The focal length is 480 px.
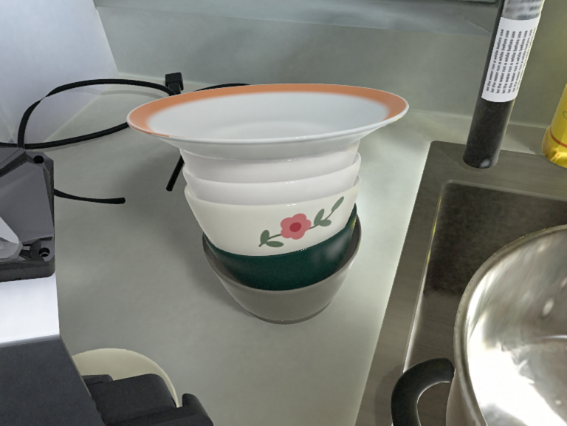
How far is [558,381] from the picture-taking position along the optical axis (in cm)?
47.1

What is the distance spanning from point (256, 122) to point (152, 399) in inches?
11.45

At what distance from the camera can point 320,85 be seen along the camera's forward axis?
1.409 feet

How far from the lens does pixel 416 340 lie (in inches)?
23.04

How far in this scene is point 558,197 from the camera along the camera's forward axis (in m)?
0.485

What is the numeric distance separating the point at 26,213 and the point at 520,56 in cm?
44.0

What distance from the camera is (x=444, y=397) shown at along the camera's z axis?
1.768ft

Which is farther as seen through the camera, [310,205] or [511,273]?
[511,273]

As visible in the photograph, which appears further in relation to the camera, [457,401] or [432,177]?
[432,177]

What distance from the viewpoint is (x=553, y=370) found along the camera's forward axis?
47.9 centimetres

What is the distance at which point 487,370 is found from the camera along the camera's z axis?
0.483 metres

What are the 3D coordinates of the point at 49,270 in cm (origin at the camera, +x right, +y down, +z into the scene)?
(-5.3, 1.3, 11.1)

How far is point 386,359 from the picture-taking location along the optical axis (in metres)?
0.368

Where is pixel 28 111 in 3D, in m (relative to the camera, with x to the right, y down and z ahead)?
(-0.309, -0.123, 0.588)

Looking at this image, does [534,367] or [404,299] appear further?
[534,367]

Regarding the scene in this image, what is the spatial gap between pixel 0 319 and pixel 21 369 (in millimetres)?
13

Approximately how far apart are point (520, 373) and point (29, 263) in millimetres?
497
